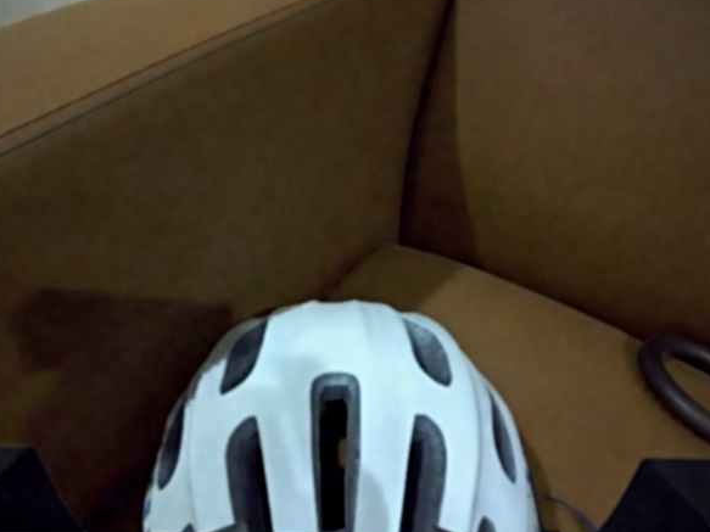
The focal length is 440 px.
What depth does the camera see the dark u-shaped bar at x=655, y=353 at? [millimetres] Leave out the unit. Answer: 369
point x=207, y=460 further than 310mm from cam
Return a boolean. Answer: false
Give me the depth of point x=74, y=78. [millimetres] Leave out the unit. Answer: 173
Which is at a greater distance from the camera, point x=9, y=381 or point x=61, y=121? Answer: point x=9, y=381
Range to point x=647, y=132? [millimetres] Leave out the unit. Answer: 332
